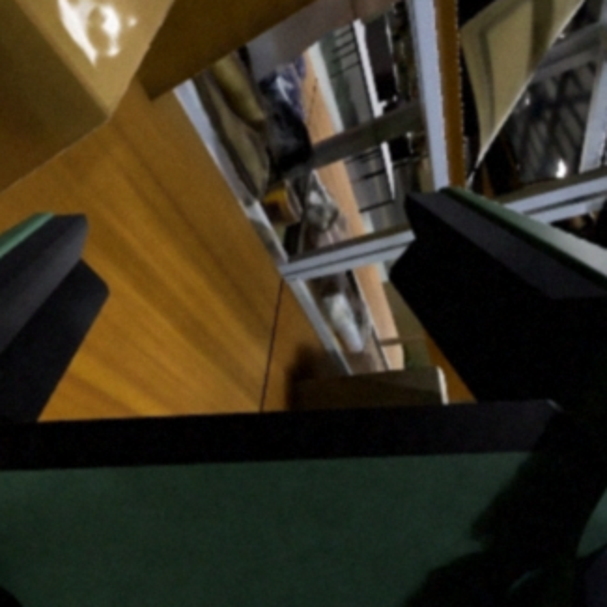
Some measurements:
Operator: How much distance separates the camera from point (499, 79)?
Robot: Point (499, 79) has a depth from the camera of 60.1cm.
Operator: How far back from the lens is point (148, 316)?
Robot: The distance between the lens and point (148, 316) is 40.0cm.
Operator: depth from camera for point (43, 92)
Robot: From the viewpoint of this photo, point (43, 92) is 16.8cm away.
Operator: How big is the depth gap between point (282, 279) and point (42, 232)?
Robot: The depth gap between point (42, 232) and the farther point (282, 279) is 75.4cm.
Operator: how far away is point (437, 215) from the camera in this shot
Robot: Relative to the camera, point (437, 215) sits at a depth of 8.0cm.
